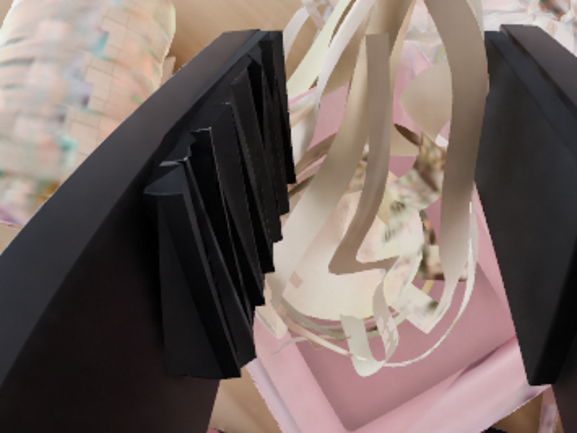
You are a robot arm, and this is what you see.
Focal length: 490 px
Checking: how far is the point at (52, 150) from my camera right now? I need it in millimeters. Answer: 157 millimeters.
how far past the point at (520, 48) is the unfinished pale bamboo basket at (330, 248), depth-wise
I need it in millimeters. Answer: 96 millimeters.
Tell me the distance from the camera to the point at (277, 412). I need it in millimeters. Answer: 125 millimeters.
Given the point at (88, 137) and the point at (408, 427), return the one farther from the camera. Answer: The point at (88, 137).
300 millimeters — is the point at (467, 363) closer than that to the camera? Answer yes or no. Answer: Yes.
